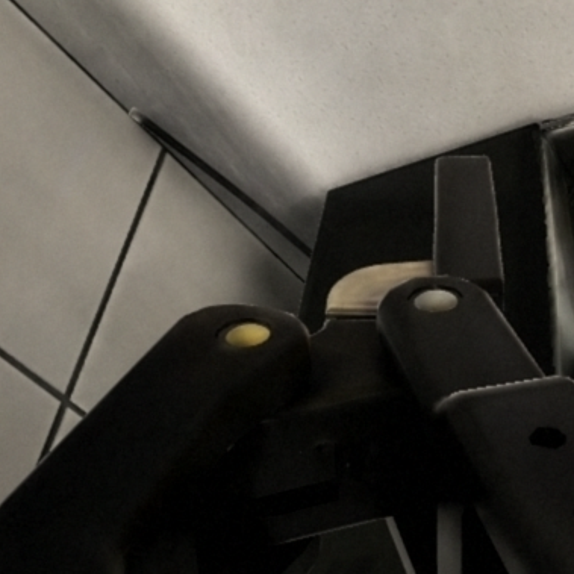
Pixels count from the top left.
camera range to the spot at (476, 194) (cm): 14.9
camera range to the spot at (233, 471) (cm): 12.0
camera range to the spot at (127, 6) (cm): 73.9
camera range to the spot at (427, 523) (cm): 12.8
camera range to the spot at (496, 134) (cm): 75.5
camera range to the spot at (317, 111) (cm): 77.3
